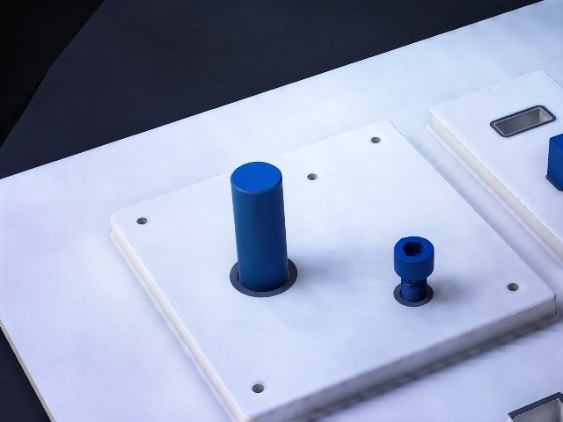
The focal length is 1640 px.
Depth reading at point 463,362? 51 centimeters.
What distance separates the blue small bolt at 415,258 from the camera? 51 centimeters.
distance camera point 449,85 62 centimeters.
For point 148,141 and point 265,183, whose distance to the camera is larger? Point 148,141.
